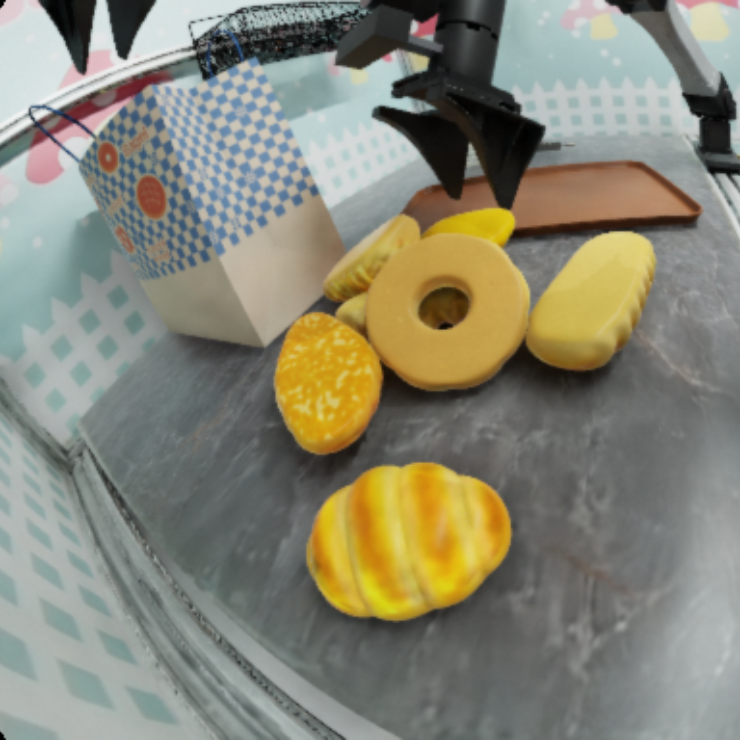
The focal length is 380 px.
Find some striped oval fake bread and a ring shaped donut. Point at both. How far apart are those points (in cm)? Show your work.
Striped oval fake bread: pixel (411, 513), depth ≈ 13.6 cm
Ring shaped donut: pixel (436, 365), depth ≈ 22.5 cm
Difference across the image ≈ 5.8 cm
Depth difference = 22.5 - 13.6 = 8.9 cm
Distance = √(difference across the image² + depth difference²) = √(5.8² + 8.9²) = 10.6 cm
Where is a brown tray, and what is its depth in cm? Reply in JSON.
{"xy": [644, 201], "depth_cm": 37.8}
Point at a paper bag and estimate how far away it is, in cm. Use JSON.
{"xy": [214, 255], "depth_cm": 28.9}
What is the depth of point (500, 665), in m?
0.11
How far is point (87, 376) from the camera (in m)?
0.42
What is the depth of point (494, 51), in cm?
23.7
